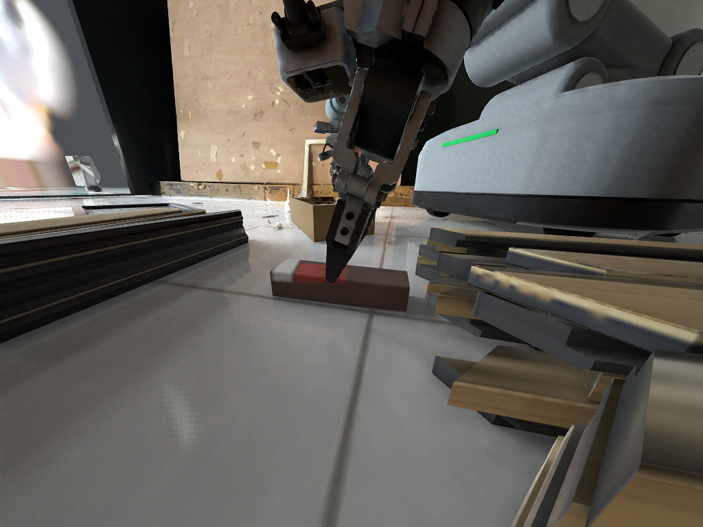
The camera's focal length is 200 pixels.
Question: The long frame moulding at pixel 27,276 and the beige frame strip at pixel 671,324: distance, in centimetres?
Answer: Approx. 30.1 cm.

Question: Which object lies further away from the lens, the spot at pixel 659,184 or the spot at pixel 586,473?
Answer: The spot at pixel 659,184.

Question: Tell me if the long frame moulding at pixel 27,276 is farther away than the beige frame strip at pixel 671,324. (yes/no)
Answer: Yes.

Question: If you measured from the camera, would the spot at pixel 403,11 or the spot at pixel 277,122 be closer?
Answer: The spot at pixel 403,11.

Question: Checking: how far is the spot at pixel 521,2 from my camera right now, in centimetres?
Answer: Approx. 35.7 cm.

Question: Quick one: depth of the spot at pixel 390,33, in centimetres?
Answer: Approx. 9.8 cm.

